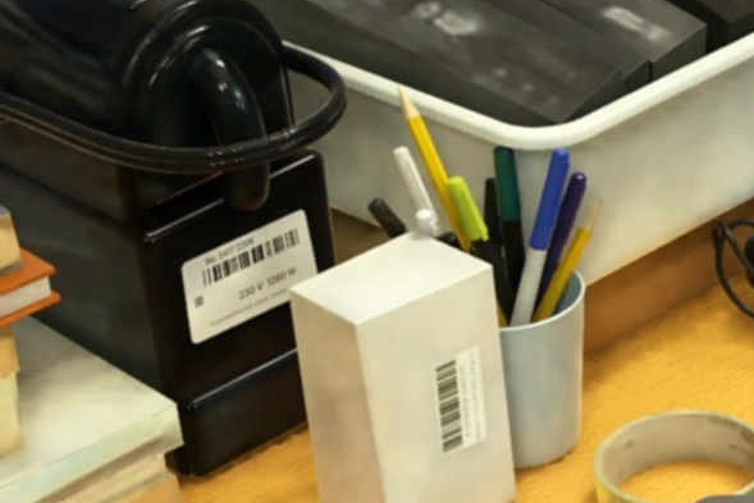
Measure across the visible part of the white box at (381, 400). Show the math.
True size ≈ 8.9 cm
Endpoints: (307, 411), (504, 382)
Size in the image = √((504 − 307)² + (411 − 382)²) = 199 px
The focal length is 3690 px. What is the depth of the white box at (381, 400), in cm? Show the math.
Distance from the camera = focal length × true size / size in the image = 3690 × 8.9 / 199 = 165.0 cm
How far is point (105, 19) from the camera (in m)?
1.665
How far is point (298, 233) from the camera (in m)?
1.716
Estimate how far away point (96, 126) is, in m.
1.660
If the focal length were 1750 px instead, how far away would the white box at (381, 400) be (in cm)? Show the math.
Distance from the camera = focal length × true size / size in the image = 1750 × 8.9 / 199 = 78.3 cm
